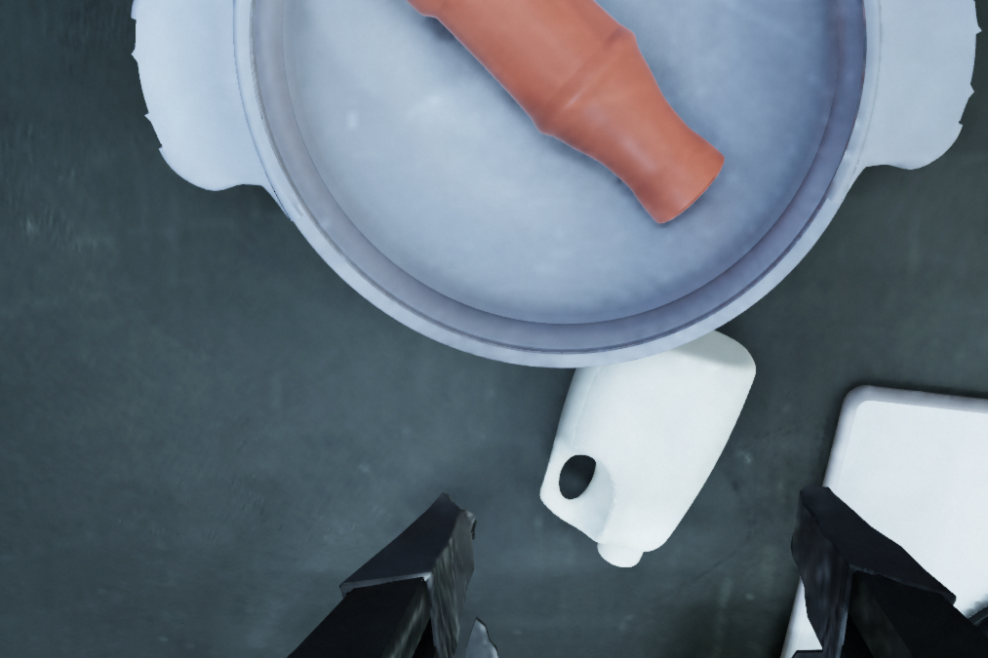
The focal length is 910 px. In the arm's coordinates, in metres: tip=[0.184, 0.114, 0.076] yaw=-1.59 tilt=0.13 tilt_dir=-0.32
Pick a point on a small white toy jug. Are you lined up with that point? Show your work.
Small white toy jug: at (700, 385)
Spot straight below the gripper: (619, 390)
Error right in the image: about 0.020 m
Error up in the image: about 0.001 m
Image right, in the arm's axes = (cos(yaw), sin(yaw)) = (cos(-1.59), sin(-1.59)) = (-0.019, -1.000)
Image up, in the arm's axes = (-sin(yaw), cos(yaw)) = (1.000, -0.019)
Move = error right * image right + error up * image up = 0.020 * (-0.019, -1.000) + 0.001 * (1.000, -0.019) = (0.001, -0.020) m
New position = tip + move = (0.184, 0.114) + (0.001, -0.020) = (0.185, 0.094) m
Length of the move = sqrt(0.001^2 + (-0.020)^2) = 0.02002 m
Lined up (within 0.02 m)? 0.02002 >= 0.02, so no
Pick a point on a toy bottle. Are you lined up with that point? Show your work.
Toy bottle: at (652, 153)
Spot straight below the gripper: (619, 390)
Error right in the image: about 0.007 m
Error up in the image: about 0.058 m
Image right, in the arm's axes = (cos(yaw), sin(yaw)) = (cos(-1.59), sin(-1.59)) = (-0.019, -1.000)
Image up, in the arm's axes = (-sin(yaw), cos(yaw)) = (1.000, -0.019)
Move = error right * image right + error up * image up = 0.007 * (-0.019, -1.000) + 0.058 * (1.000, -0.019) = (0.058, -0.008) m
New position = tip + move = (0.184, 0.114) + (0.058, -0.008) = (0.242, 0.106) m
Length of the move = sqrt(0.058^2 + (-0.008)^2) = 0.059 m
Lined up (within 0.02 m)? 0.059 >= 0.02, so no
